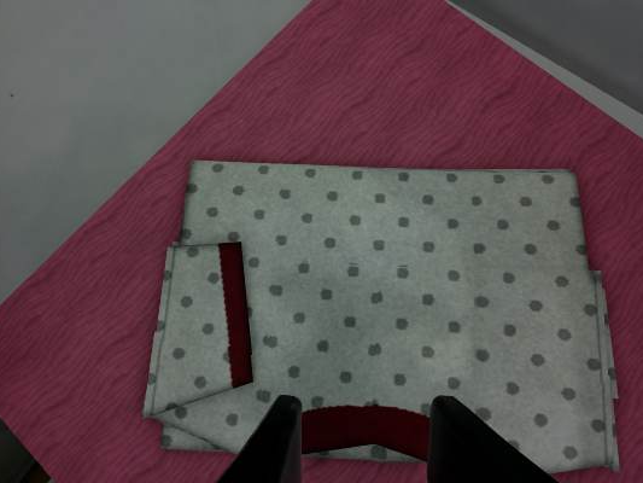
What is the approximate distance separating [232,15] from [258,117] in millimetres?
190

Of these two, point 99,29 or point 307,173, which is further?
point 99,29

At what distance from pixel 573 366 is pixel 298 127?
0.862ft

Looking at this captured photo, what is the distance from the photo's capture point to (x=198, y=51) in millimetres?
432

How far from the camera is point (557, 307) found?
27.7 cm

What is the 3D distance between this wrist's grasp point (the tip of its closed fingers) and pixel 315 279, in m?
0.20

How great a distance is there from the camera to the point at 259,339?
0.932ft

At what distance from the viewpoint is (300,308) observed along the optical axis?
287 mm

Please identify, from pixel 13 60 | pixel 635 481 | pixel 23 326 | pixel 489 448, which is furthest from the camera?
pixel 13 60

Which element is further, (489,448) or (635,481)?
(635,481)

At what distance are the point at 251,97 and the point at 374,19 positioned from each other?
12.5cm

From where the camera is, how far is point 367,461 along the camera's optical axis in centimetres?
27.4

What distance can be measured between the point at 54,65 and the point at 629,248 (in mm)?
569

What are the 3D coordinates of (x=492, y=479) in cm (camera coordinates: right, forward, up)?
(2.8, 6.5, -3.9)

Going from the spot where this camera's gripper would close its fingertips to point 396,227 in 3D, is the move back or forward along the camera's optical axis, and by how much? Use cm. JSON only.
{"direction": "forward", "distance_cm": 19.9}

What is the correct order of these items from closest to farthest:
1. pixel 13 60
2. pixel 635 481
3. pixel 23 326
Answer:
pixel 635 481 → pixel 23 326 → pixel 13 60

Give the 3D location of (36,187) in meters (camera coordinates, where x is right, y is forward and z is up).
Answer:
(-0.289, 0.407, 0.055)

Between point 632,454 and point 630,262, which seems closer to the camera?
point 632,454

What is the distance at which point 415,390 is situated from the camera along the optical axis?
27.3cm

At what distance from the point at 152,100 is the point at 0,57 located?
0.603 ft

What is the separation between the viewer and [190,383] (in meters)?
0.28

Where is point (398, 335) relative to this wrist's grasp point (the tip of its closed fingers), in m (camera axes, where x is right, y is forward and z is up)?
(0.044, 0.184, -0.021)

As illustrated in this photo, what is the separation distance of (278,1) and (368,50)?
17.0cm

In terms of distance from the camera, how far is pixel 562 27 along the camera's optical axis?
1.312ft

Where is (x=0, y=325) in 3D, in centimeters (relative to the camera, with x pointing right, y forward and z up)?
(-24.2, 30.1, -6.3)

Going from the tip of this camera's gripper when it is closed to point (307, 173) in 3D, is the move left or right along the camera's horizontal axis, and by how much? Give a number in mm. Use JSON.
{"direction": "left", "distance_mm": 21}

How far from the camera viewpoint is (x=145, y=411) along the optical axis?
274mm
